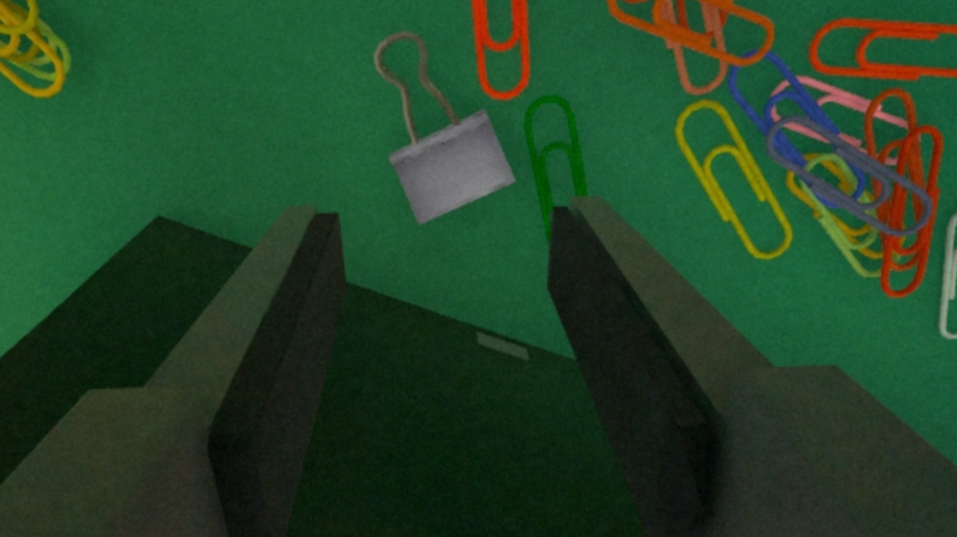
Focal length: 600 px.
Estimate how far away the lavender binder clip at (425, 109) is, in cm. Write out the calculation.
Actual size ≈ 2.7 cm
Edge pixels: (392, 34), (467, 203)
Apparent size = √((467 - 392)² + (203 - 34)²) = 185 px
Distance from the camera = focal length × actual size / apparent size = 600 × 2.7 / 185 = 8.8 cm
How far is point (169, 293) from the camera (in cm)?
8.5
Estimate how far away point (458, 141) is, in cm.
9.3
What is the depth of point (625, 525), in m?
0.079
